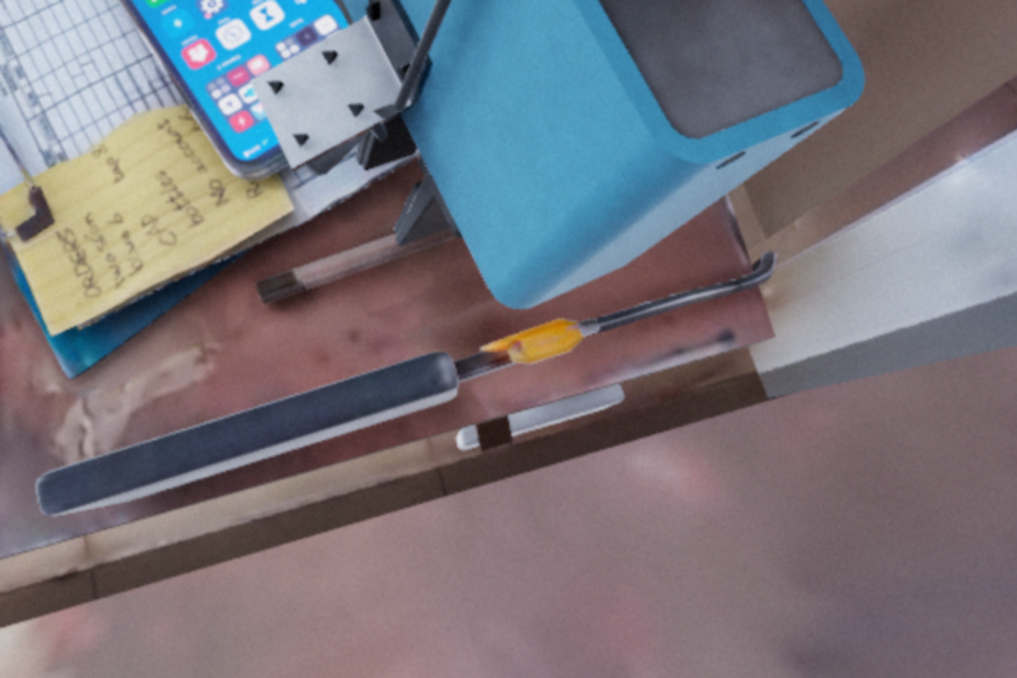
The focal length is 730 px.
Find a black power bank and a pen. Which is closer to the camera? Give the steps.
Black power bank: at (341, 401), depth: about 22.3 cm
Pen: at (326, 274), depth: about 29.5 cm
Comparison: 22.3 < 29.5
Answer: black power bank
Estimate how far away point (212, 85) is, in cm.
30.1
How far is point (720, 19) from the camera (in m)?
0.12
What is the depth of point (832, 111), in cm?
12.3
